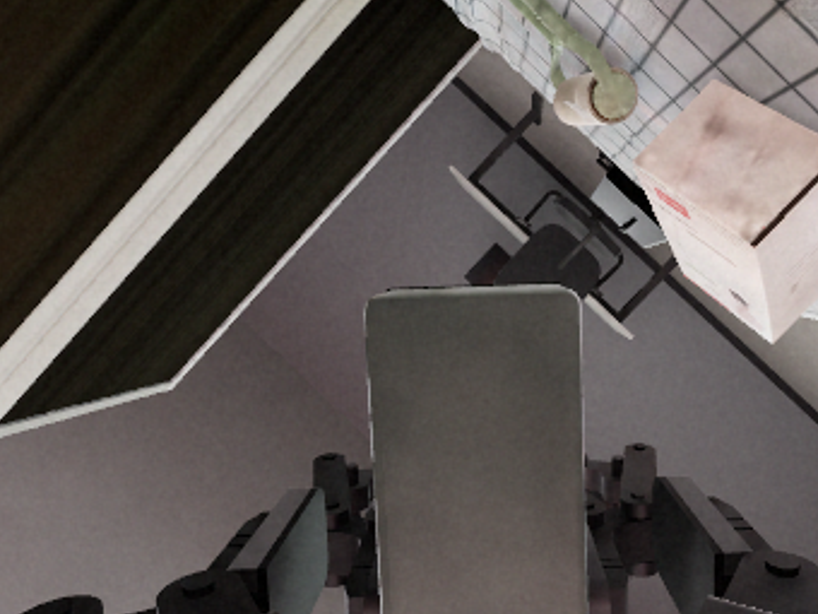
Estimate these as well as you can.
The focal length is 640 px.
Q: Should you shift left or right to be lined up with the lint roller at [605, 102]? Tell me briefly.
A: Going by the photo, right.
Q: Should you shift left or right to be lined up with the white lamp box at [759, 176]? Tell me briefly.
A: Going by the photo, right.
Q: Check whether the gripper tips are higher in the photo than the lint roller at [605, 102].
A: No.
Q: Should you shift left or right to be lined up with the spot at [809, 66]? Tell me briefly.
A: Going by the photo, right.
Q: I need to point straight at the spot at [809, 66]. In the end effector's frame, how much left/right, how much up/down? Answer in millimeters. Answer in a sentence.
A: Go 167mm right and 150mm up.
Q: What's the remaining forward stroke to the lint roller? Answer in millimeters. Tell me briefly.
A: 385mm from the fingertips.
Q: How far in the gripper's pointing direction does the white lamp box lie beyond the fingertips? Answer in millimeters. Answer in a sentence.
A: It's 240mm.
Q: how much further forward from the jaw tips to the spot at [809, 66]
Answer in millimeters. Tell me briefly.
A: 199mm more.
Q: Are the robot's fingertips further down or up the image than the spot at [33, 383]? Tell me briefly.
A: The robot's fingertips are further down in the image.
